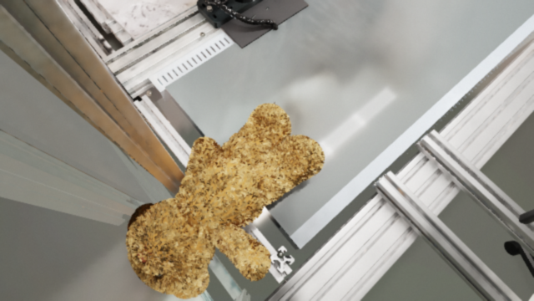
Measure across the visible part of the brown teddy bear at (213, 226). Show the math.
Physical span ≈ 28.9 cm
Opposite edges: (158, 291), (293, 134)
Apparent span = √((293 − 158)² + (291 − 134)²) = 207 px
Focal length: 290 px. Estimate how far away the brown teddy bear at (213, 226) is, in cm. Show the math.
Distance = focal length × physical span ÷ apparent span = 290 × 28.9 ÷ 207 = 40.5 cm
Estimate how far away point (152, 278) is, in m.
0.381
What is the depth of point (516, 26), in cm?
62.1
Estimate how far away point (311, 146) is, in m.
0.428
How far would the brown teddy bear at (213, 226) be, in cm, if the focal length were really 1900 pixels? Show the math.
Distance = focal length × physical span ÷ apparent span = 1900 × 28.9 ÷ 207 = 265.3 cm
